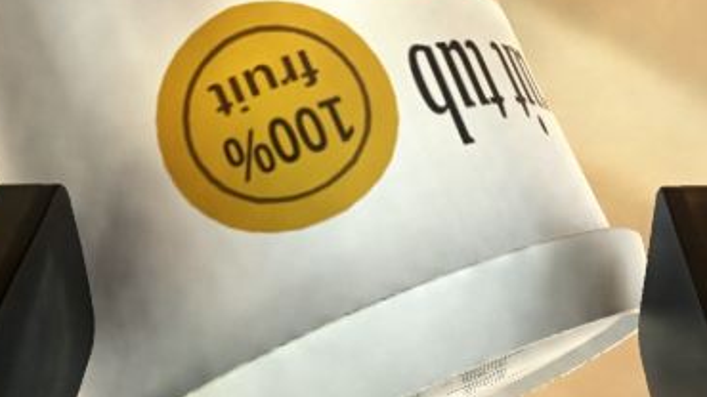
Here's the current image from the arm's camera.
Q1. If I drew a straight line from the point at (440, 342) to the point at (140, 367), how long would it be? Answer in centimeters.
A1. The distance is about 3.4 cm.

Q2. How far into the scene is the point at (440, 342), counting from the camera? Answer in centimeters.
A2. Roughly 11.8 cm.

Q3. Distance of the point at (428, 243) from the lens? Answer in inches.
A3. 4.8 in or so.

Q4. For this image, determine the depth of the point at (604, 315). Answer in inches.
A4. It's 5.0 in away.

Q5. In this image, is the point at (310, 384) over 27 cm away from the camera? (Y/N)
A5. N

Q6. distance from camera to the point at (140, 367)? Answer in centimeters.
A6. Close to 12.8 cm.

